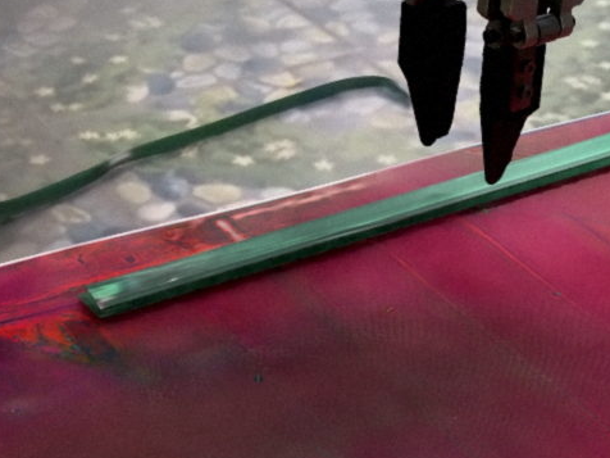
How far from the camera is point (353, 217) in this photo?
2.188ft

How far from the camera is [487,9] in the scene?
1.978 feet

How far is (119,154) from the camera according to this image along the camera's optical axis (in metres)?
1.745

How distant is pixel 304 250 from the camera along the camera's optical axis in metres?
0.649

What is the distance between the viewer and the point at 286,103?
74.32 inches

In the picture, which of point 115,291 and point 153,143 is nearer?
point 115,291

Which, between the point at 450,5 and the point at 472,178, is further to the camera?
the point at 472,178

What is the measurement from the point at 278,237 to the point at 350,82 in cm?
129.4

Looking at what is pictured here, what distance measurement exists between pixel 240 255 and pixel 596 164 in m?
0.172

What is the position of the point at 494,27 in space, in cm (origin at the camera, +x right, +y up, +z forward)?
(6.8, 7.2, 61.3)

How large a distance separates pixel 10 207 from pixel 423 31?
1.078 m

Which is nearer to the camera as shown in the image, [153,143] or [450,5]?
[450,5]

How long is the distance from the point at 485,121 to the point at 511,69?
0.025 metres

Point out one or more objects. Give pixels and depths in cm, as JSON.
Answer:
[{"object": "green strip scraps", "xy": [200, 132], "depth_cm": 181.7}]

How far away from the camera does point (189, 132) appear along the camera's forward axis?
1.806 metres

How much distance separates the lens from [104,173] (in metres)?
1.748

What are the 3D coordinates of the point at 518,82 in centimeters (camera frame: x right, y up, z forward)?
(7.8, 5.3, 62.4)

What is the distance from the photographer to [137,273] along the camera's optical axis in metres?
0.625
